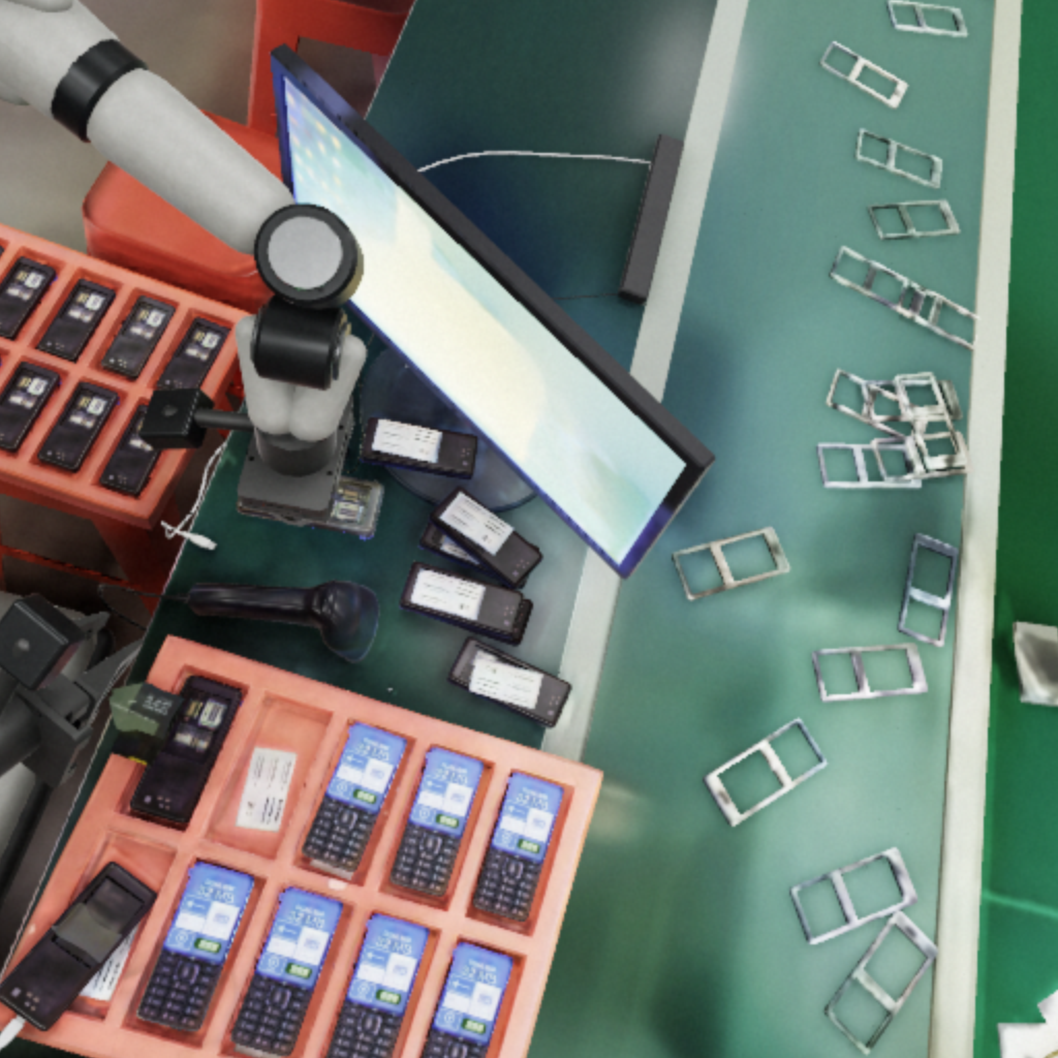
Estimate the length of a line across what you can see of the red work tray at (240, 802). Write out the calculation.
Real span ≈ 38.2 cm
Opposite edges: (74, 830), (549, 966)
Span in the image = √((549 − 74)² + (966 − 830)²) = 494 px
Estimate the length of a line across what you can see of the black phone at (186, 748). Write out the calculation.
Real span ≈ 11.2 cm
Opposite edges: (157, 817), (216, 682)
Span in the image = √((216 − 157)² + (817 − 682)²) = 147 px
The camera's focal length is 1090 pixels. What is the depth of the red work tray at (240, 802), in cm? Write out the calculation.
Distance = focal length × real span ÷ span in the image = 1090 × 38.2 ÷ 494 = 84.3 cm
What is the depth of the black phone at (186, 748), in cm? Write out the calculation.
Distance = focal length × real span ÷ span in the image = 1090 × 11.2 ÷ 147 = 83.0 cm
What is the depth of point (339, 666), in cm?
101.3
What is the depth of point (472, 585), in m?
1.048
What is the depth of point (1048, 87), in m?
1.620
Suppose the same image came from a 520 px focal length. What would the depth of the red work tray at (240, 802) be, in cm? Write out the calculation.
Distance = focal length × real span ÷ span in the image = 520 × 38.2 ÷ 494 = 40.2 cm
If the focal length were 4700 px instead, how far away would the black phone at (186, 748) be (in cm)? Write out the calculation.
Distance = focal length × real span ÷ span in the image = 4700 × 11.2 ÷ 147 = 358.1 cm
